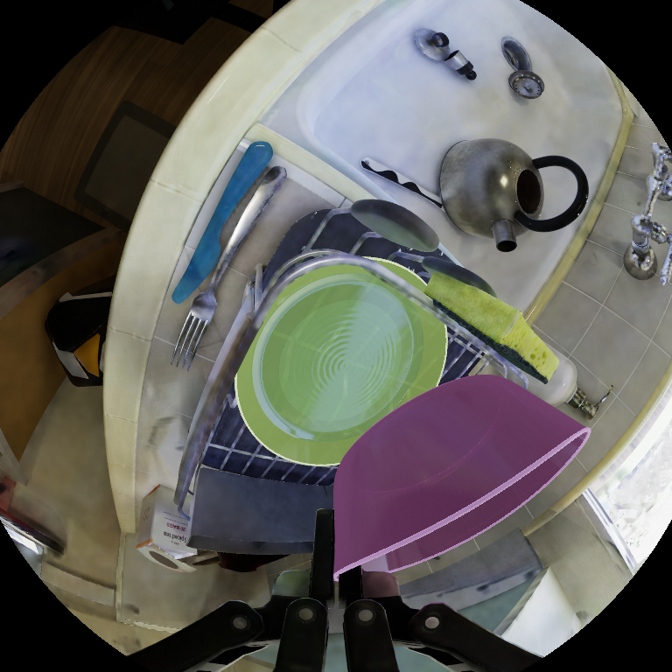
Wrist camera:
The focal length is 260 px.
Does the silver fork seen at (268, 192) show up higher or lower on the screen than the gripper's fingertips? The silver fork seen at (268, 192) is higher in the frame.
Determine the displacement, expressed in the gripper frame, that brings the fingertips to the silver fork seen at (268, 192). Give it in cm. You'd move 5.8 centimetres left, 15.5 centimetres up and 16.7 centimetres forward.
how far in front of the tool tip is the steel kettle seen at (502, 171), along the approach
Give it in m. I'd say 0.273 metres.
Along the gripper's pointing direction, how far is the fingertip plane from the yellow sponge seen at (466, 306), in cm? Approximately 6.5 centimetres.
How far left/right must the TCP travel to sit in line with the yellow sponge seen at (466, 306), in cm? About 6.9 centimetres right, I think.
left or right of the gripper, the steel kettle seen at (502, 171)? Right!
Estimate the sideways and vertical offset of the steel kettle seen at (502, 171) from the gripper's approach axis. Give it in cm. To center the steel kettle seen at (502, 171) on the tool axis, the gripper moves 23.9 centimetres right and 23.7 centimetres up.
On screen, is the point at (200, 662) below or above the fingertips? The point at (200, 662) appears below the fingertips in the shot.
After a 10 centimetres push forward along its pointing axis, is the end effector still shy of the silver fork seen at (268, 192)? yes
